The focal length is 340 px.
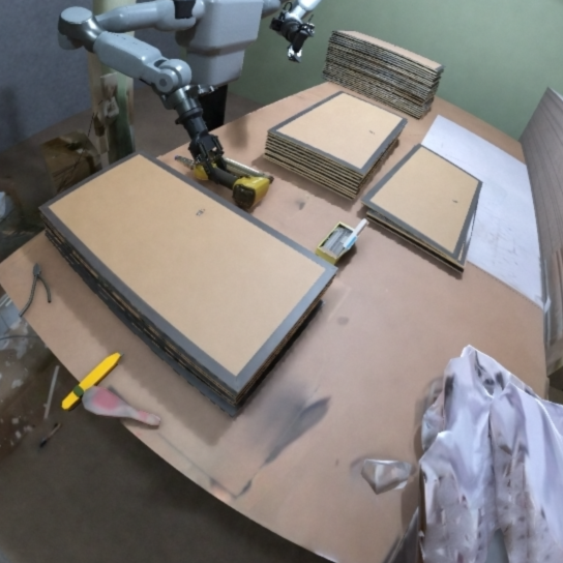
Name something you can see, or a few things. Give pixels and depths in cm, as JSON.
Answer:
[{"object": "yellow black nail gun", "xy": [252, 185], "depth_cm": 78.7}]

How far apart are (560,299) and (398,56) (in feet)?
4.281

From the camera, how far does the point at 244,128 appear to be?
1.090 m

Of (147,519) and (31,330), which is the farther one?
(31,330)

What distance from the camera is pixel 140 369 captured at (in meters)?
0.539

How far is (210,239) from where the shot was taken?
628 millimetres

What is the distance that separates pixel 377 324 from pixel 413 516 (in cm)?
38.8

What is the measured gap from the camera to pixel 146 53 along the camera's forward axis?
672mm

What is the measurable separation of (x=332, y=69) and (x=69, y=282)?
63.83 inches

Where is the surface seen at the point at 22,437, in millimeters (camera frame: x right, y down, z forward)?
(-1149, 706, 1102)

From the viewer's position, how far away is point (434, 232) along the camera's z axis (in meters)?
0.849

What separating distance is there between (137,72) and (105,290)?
0.547 metres

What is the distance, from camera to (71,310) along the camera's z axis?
0.575 m

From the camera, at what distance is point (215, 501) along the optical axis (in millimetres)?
1156

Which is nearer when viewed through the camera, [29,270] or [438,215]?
[29,270]

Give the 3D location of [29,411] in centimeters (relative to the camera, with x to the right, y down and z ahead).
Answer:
(-114.3, 60.5, 118.2)

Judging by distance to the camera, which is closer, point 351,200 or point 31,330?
point 351,200

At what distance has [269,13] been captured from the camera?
1058mm
